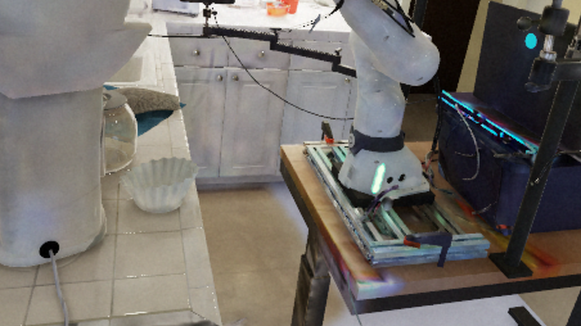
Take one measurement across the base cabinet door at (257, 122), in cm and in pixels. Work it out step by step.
Actual span ≈ 30.1 cm
Edges: (223, 120), (281, 125)
Span in the image = √((281 - 223)² + (125 - 120)²) = 58 px
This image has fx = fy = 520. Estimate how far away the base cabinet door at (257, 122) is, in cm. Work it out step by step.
Depth = focal length · actual span / span in the image = 520 · 30.1 / 58 = 269.9 cm
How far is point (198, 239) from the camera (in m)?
0.91
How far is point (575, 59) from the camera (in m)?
0.61
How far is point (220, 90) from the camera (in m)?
2.52
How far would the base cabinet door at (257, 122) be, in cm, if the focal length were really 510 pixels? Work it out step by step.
Depth = focal length · actual span / span in the image = 510 · 30.1 / 58 = 264.7 cm
